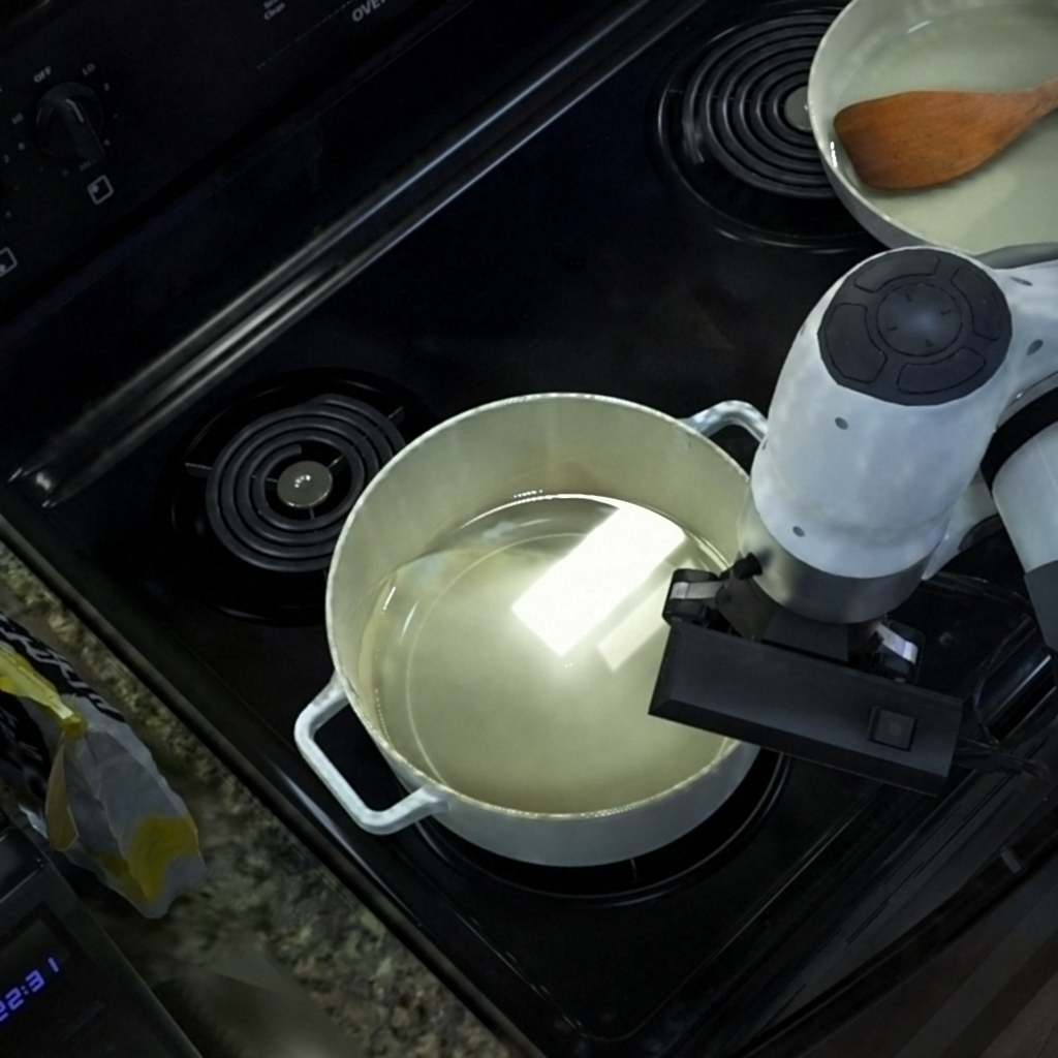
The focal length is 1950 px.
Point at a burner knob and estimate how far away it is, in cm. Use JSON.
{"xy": [66, 103], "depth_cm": 109.2}
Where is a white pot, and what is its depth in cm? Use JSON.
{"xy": [460, 639], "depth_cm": 109.0}
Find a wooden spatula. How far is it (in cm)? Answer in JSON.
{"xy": [992, 117], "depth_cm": 130.6}
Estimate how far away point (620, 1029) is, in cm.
102.9
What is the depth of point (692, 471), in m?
1.07
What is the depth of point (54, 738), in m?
1.01
